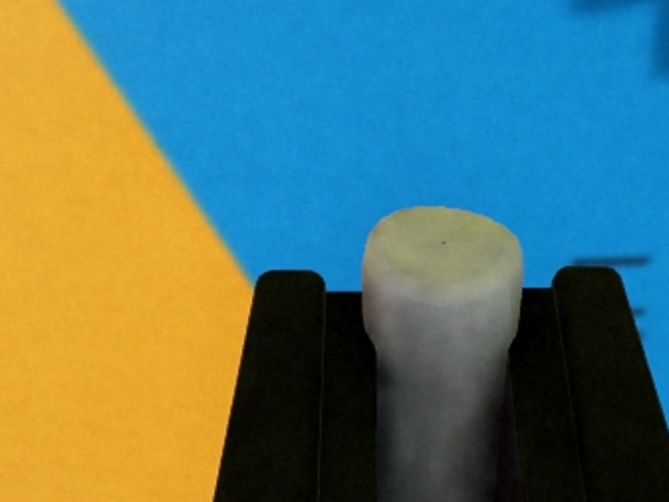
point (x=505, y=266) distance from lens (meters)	0.077
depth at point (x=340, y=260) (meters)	0.146
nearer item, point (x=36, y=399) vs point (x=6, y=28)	point (x=6, y=28)
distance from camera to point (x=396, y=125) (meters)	0.135
